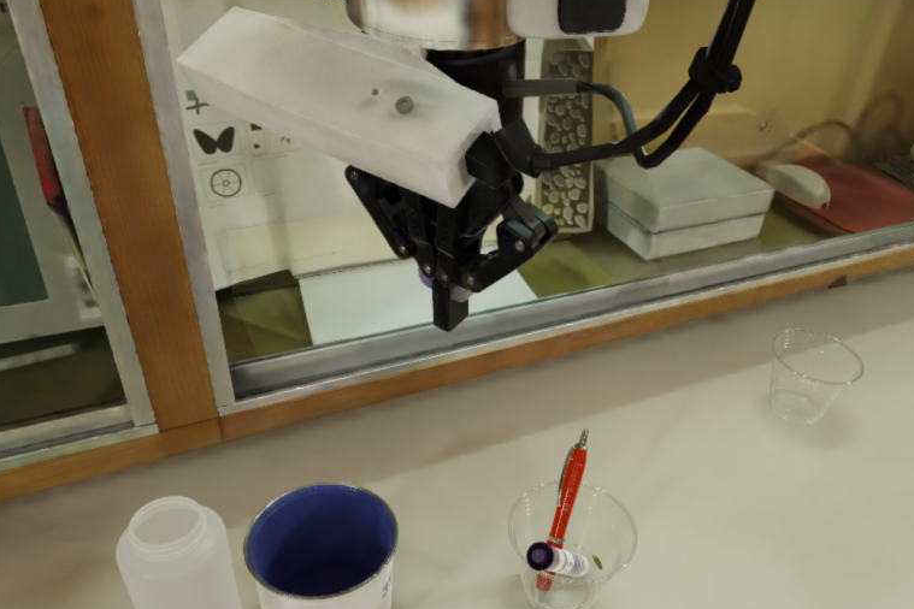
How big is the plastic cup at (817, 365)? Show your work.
Actual size ≈ 9.9 cm
Edge pixels: (814, 422), (819, 332)
Size in the image = sqrt((819 - 814)^2 + (422 - 332)^2) = 90 px
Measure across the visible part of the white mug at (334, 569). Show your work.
Actual size ≈ 8.8 cm
Edge pixels: (259, 594), (394, 550)
Size in the image = sqrt((394 - 259)^2 + (594 - 550)^2) = 142 px
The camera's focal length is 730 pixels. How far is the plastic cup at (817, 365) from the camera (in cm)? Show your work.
Depth = focal length * actual size / size in the image = 730 * 9.9 / 90 = 80.3 cm
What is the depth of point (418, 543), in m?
0.596
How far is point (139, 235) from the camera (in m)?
0.435
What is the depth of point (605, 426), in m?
0.741
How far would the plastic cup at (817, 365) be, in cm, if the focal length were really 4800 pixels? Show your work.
Depth = focal length * actual size / size in the image = 4800 * 9.9 / 90 = 528.0 cm
